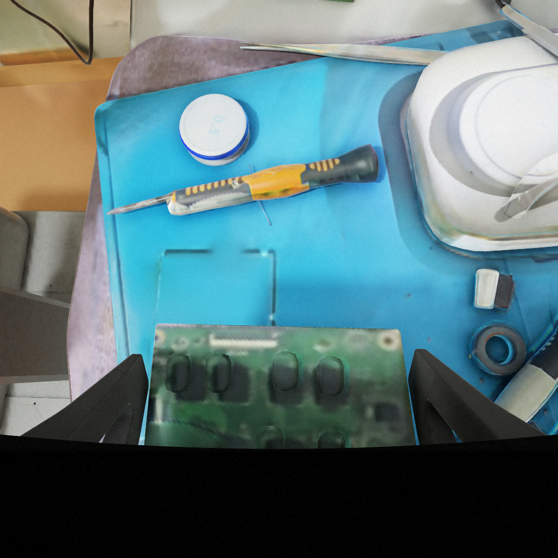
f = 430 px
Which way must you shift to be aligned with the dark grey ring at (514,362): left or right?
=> Right
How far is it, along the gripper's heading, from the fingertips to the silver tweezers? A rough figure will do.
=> 6 inches
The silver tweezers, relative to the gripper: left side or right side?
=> Right
